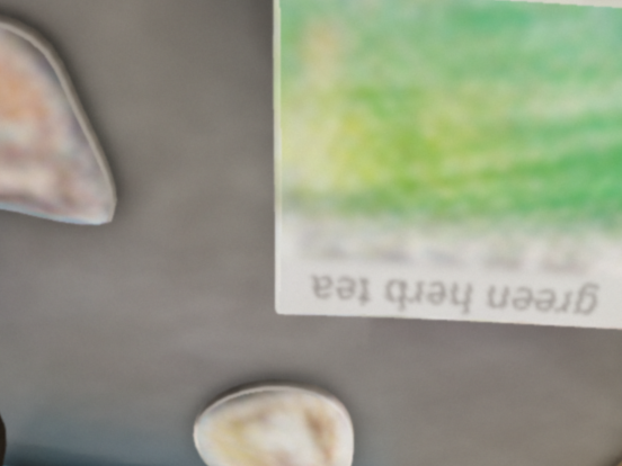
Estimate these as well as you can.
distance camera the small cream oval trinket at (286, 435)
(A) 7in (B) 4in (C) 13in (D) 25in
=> (C) 13in
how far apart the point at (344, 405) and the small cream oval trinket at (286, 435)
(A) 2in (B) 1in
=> (B) 1in
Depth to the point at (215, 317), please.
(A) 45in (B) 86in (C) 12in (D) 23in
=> (C) 12in
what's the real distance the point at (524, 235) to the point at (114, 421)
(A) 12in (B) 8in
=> (B) 8in
